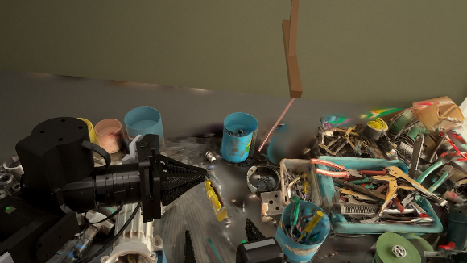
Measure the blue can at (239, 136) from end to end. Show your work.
Actual size ≈ 15.7 cm
Opposite edges: (237, 162), (242, 113)
Size in pixels = √((242 − 237)² + (162 − 113)²) = 49 px
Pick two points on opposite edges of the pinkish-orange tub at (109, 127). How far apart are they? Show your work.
Actual size ≈ 10.7 cm
Opposite edges: (105, 119), (116, 152)
Size in pixels = √((116 − 105)² + (152 − 119)²) = 35 px
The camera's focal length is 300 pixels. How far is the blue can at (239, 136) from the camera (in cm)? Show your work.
Distance = focal length × actual size ÷ size in pixels = 300 × 15.7 ÷ 49 = 96.1 cm
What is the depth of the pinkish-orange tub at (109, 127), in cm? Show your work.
Distance = focal length × actual size ÷ size in pixels = 300 × 10.7 ÷ 35 = 91.7 cm
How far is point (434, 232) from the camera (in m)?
0.762
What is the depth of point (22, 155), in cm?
31.8
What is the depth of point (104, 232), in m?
0.724
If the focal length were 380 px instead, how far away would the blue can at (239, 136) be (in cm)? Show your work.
Distance = focal length × actual size ÷ size in pixels = 380 × 15.7 ÷ 49 = 121.8 cm
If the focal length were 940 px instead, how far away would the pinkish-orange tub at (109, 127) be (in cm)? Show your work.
Distance = focal length × actual size ÷ size in pixels = 940 × 10.7 ÷ 35 = 287.4 cm
